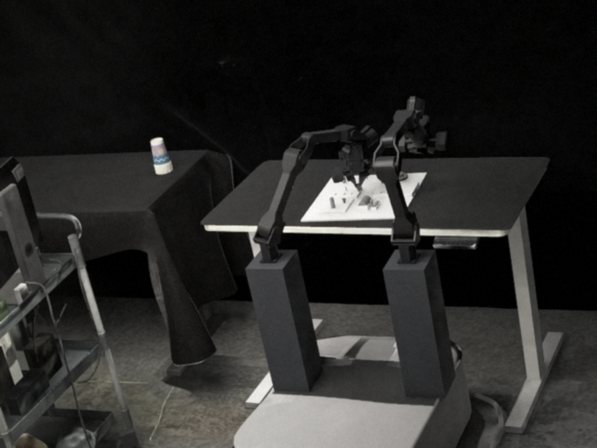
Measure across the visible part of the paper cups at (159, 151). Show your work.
True span ≈ 15.2 cm
Endpoints: (156, 138), (165, 173)
Span in the image = √((165 − 156)² + (173 − 138)²) = 36 px
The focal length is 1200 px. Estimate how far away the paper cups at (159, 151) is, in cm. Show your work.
Distance from the camera = focal length × true span / span in the image = 1200 × 15.2 / 36 = 506.7 cm
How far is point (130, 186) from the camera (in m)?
5.043
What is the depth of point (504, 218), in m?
4.086
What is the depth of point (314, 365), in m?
4.309
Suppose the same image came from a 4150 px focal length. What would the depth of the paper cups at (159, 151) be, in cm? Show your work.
Distance from the camera = focal length × true span / span in the image = 4150 × 15.2 / 36 = 1752.2 cm
